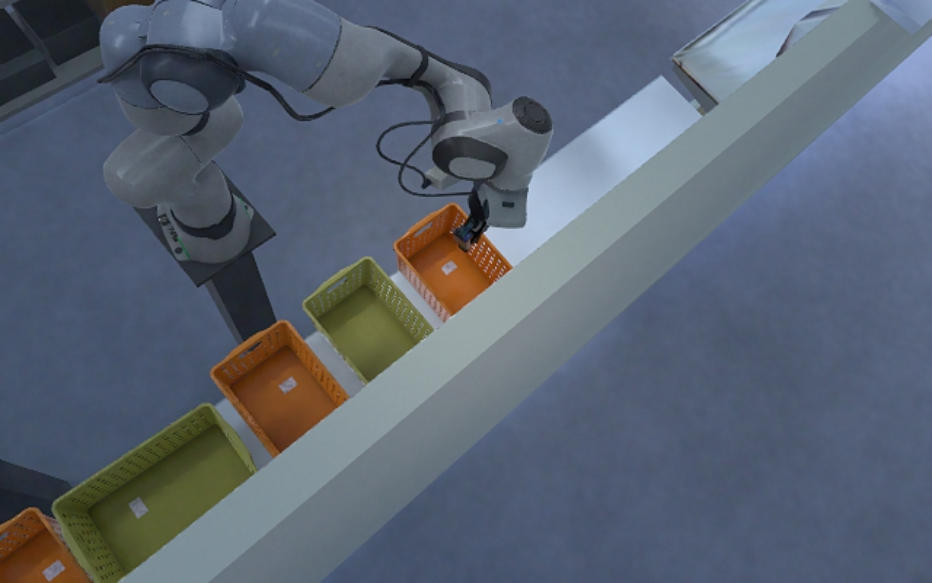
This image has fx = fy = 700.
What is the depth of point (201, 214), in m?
1.289
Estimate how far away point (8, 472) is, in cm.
175.2
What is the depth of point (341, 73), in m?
0.883
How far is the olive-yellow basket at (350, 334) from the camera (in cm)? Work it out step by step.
True size ≈ 17.0 cm
Edges: (330, 346), (398, 289)
Apparent size = √((398 − 330)² + (346 − 289)²) = 89 px
Distance = focal length × true size / apparent size = 700 × 17.0 / 89 = 133.7 cm
